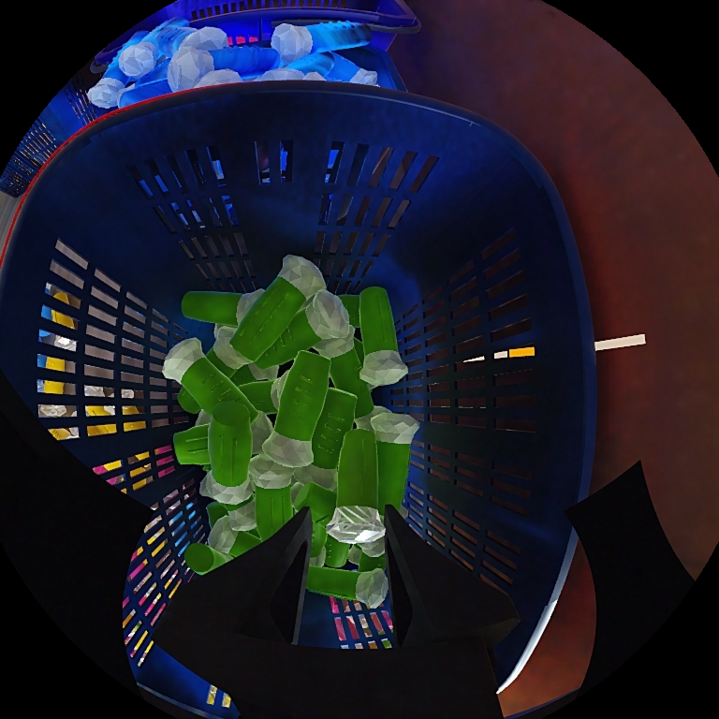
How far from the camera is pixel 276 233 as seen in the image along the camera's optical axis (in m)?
0.111

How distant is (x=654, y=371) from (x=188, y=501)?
0.748 feet

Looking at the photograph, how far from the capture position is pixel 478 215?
0.088 m

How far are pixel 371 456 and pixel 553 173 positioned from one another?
0.470 feet

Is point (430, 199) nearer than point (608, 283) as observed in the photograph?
No

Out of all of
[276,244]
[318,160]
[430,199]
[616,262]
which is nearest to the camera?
[616,262]

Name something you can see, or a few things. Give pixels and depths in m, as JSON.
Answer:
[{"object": "blue basket", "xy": [422, 250], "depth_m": 0.123}, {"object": "green cylinder", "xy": [257, 335], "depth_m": 0.121}]

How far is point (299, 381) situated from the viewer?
4.84 inches

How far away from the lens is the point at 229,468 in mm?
108

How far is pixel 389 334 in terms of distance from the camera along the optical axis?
0.148 metres

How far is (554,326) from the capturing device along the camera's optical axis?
65 millimetres

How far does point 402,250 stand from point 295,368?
7.7cm

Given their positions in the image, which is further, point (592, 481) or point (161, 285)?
point (161, 285)

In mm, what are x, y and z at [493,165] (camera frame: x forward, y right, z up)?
(68, 44, 64)

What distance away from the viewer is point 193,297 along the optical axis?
0.138 m

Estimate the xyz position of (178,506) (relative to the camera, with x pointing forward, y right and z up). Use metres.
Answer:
(0.124, -0.108, -0.088)

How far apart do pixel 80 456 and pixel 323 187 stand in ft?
0.439

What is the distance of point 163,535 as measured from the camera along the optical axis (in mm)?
101
